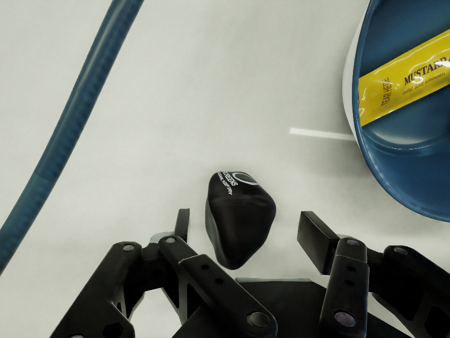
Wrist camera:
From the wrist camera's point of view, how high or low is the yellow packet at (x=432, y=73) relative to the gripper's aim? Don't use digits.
Up: ninety millimetres
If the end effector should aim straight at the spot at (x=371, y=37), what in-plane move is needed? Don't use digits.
Right: eighty-six millimetres / up: one hundred twelve millimetres
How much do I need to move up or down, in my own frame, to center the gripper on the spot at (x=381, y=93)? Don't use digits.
Up: seventy-eight millimetres
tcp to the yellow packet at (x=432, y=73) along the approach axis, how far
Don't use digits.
Twenty-nine millimetres
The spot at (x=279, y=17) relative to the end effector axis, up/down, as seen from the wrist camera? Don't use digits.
Up: one hundred twenty-four millimetres
